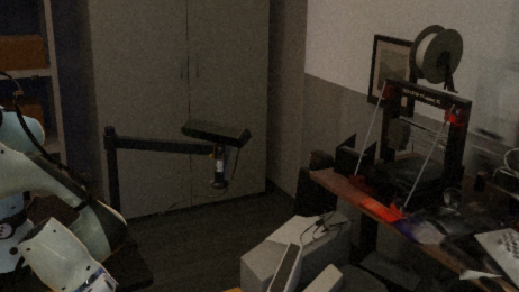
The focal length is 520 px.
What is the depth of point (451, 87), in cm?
194.0
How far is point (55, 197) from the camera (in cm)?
178.2
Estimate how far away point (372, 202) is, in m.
1.958
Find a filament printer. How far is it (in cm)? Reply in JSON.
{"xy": [427, 178], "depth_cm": 194.9}
